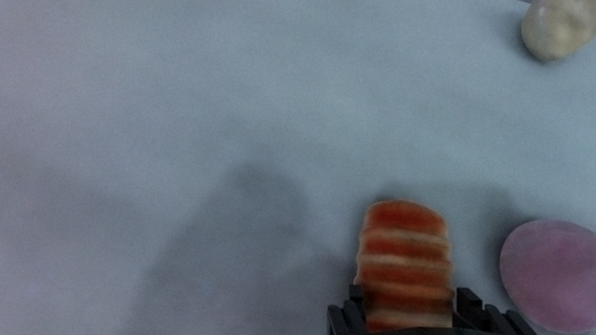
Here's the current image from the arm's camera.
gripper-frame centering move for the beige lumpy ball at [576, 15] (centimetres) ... 17 right, 21 up
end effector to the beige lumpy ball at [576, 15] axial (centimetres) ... 8
